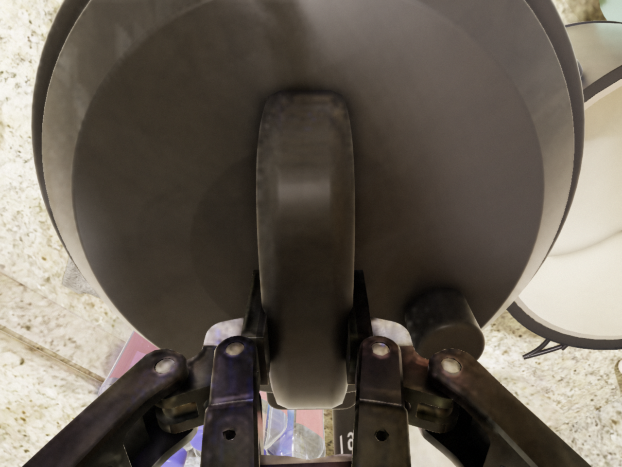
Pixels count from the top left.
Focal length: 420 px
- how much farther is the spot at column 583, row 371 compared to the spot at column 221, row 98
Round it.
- 47cm.
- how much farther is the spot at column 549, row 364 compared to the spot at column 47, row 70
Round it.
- 43cm.
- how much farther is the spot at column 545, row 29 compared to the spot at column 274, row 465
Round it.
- 8cm.
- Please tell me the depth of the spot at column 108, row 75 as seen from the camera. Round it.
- 15cm.
